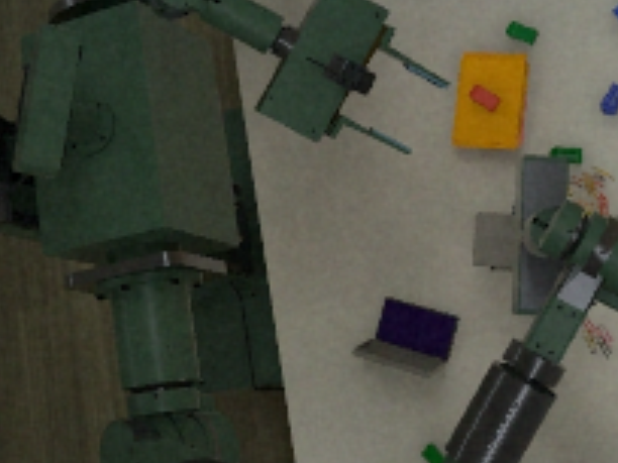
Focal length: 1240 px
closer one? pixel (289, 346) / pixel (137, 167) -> pixel (137, 167)
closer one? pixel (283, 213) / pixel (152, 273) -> pixel (152, 273)
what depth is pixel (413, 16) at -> 1.58 m
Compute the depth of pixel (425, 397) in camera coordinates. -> 1.52 m
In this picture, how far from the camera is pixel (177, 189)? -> 1.40 m
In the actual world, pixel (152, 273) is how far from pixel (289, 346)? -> 0.26 m
